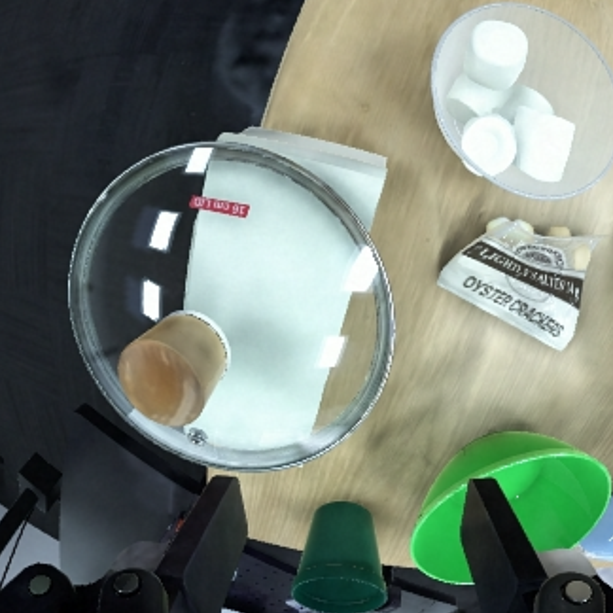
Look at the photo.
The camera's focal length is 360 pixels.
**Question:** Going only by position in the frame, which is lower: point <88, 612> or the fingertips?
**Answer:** Point <88, 612>

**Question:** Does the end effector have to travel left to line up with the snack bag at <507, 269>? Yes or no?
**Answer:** No

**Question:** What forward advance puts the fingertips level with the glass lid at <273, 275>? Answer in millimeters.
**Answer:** 52 mm

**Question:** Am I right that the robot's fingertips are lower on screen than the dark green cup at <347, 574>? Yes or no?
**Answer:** No

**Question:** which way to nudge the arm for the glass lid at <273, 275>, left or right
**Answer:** Left

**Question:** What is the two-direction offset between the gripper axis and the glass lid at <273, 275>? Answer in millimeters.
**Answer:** 30 mm to the left, 59 mm up

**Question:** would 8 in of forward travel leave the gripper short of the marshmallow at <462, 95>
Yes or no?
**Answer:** No

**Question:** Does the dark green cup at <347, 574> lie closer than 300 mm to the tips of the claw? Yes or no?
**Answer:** Yes

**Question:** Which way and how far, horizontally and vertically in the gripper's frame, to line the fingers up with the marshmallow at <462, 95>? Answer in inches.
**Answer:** 2.0 in to the right, 5.9 in up

